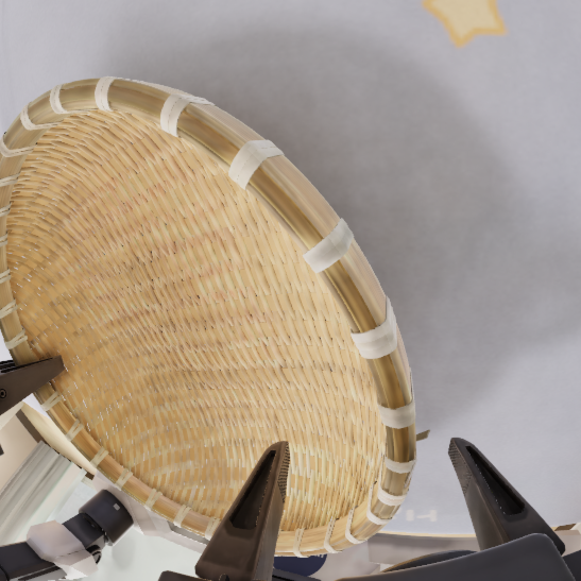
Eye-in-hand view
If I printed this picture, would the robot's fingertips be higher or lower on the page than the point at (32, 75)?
Lower.
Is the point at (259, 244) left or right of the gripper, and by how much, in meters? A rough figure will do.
0.05m left.
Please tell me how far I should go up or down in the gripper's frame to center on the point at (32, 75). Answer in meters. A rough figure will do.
0.21m up.
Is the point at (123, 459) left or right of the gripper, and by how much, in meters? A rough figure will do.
0.19m left.
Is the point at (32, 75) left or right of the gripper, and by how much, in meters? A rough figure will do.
0.24m left.
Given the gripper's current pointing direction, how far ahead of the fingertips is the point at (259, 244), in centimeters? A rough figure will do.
5cm.
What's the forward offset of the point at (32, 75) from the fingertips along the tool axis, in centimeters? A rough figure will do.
7cm.
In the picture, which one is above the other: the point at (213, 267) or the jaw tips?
The point at (213, 267).
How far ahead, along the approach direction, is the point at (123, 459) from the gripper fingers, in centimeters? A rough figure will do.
6cm.
